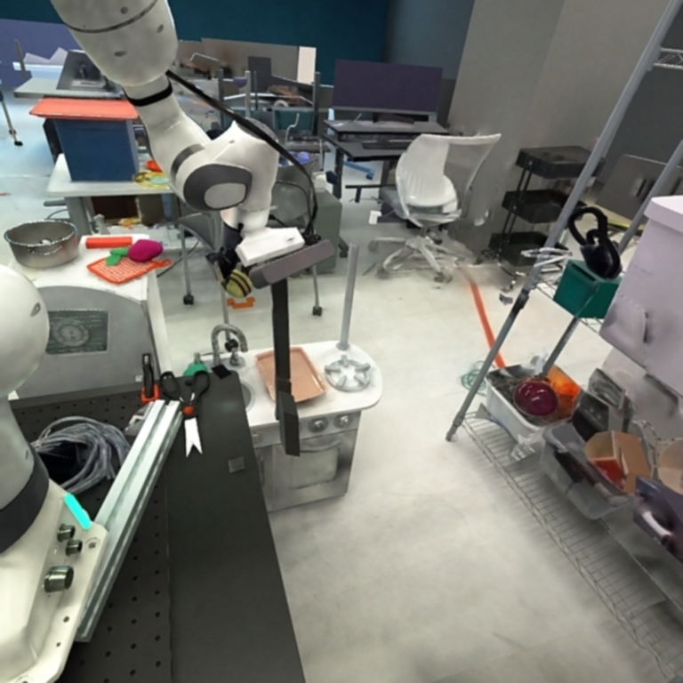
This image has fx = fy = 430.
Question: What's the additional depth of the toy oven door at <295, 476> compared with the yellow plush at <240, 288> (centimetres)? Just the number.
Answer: 36.9

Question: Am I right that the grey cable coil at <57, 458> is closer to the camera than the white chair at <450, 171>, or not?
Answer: yep

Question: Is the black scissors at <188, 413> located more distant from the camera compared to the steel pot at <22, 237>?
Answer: nope

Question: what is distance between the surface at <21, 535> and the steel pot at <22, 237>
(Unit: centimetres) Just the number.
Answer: 71.9

